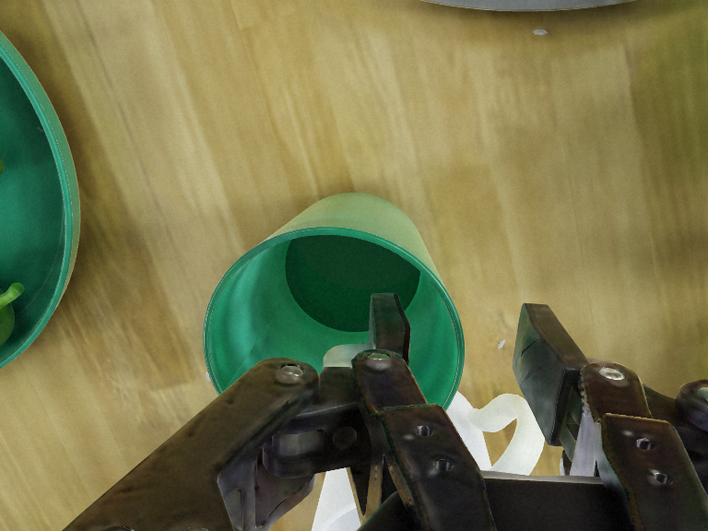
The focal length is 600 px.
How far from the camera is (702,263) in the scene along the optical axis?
240 mm

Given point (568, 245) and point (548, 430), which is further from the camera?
point (568, 245)

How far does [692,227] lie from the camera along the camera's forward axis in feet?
0.771

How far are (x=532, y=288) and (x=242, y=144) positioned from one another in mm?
132

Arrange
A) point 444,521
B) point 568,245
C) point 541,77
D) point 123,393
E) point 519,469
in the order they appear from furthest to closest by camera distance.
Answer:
point 123,393
point 568,245
point 541,77
point 519,469
point 444,521

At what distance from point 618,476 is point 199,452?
0.065 meters

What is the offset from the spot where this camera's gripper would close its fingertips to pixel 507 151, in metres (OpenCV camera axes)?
(0.030, -0.062, 0.059)

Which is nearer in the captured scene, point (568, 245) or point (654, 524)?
point (654, 524)

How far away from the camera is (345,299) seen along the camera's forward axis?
9.58 inches

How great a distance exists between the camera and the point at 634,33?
0.213 m

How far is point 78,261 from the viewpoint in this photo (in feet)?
0.861

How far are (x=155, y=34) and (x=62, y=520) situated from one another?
0.820 feet

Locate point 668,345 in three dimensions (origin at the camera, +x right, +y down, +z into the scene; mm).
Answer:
(133, 34, 253)

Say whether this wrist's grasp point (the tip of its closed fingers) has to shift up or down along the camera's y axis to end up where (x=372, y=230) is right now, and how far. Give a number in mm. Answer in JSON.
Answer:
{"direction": "up", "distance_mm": 28}

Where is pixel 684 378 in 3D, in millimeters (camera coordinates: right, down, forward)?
(142, 48, 257)

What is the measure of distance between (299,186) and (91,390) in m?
0.143

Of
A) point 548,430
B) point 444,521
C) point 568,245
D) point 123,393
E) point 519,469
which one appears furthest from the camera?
point 123,393

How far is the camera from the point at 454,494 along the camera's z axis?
0.276 feet

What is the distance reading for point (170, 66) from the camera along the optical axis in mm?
231

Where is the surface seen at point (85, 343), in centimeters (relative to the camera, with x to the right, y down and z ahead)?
(-12.4, 3.6, 27.6)

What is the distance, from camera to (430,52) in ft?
0.725

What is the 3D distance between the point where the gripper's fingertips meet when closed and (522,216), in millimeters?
85

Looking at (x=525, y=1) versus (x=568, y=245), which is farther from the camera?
(x=568, y=245)

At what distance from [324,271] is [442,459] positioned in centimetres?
15.4

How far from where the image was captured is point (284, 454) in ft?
0.401

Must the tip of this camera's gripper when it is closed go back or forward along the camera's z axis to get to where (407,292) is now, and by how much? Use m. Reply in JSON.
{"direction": "forward", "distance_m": 0.068}
